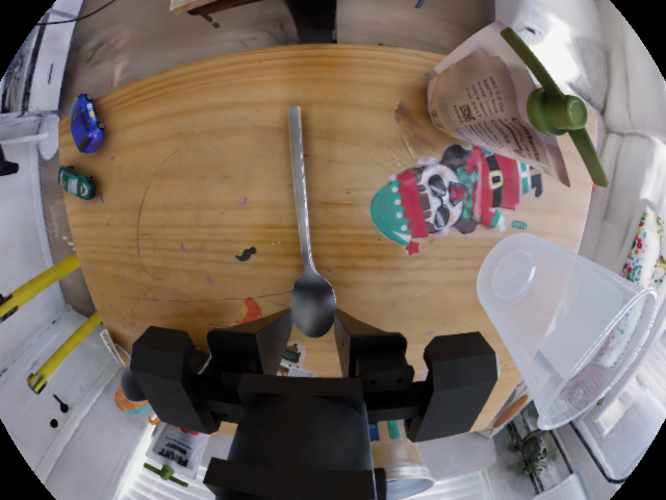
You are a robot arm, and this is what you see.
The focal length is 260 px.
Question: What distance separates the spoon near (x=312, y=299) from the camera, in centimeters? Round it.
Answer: 19 centimeters or so.

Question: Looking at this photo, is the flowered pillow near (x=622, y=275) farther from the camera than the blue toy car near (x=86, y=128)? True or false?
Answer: True

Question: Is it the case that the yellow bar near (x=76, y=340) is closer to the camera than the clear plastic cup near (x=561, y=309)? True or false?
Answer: False

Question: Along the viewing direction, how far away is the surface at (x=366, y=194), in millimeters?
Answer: Roughly 185 millimeters.

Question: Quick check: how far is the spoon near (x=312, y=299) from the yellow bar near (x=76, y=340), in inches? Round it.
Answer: 58 inches

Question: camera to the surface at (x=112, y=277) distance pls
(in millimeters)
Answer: 220 millimeters, roughly.

